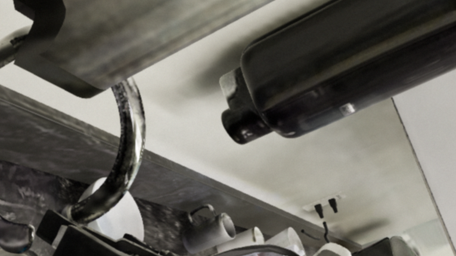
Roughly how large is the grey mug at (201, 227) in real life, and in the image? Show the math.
Actual size ≈ 10.0 cm
Endpoints: (181, 235), (229, 217)
Apparent size = sqrt((229 - 181)^2 + (235 - 217)^2) = 51 px
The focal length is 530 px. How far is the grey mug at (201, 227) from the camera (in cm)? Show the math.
Depth = focal length * actual size / apparent size = 530 * 10.0 / 51 = 103.9 cm
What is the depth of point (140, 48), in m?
0.231
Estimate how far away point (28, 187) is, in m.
0.693
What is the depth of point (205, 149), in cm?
87.8
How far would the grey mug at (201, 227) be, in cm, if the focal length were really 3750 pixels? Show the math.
Depth = focal length * actual size / apparent size = 3750 * 10.0 / 51 = 735.3 cm
